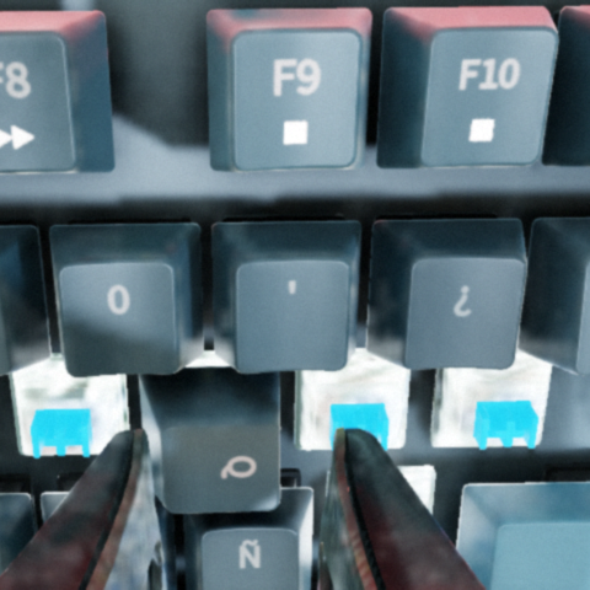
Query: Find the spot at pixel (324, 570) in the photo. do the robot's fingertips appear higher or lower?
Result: higher
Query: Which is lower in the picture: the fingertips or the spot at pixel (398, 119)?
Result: the fingertips
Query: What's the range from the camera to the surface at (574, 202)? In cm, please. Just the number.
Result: 11.7
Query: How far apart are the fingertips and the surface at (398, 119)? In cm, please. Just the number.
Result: 4.3
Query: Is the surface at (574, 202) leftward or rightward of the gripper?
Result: right
